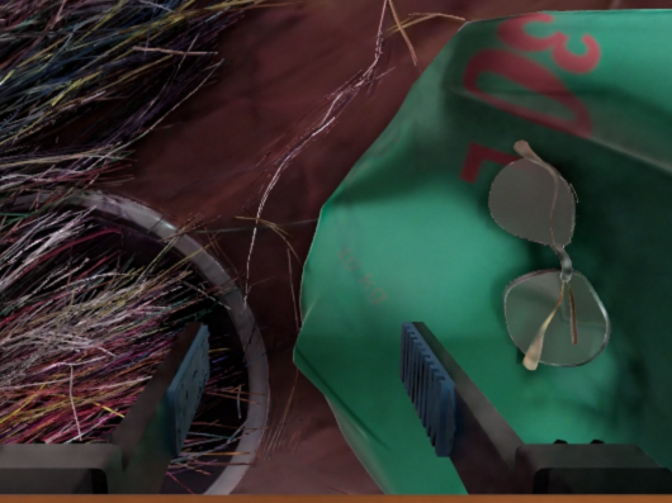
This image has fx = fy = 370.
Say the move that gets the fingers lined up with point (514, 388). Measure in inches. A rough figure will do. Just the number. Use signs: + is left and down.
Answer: [-5, 3]
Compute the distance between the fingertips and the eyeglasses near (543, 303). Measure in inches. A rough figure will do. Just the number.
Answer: 6
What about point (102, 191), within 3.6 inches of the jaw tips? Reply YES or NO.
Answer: NO
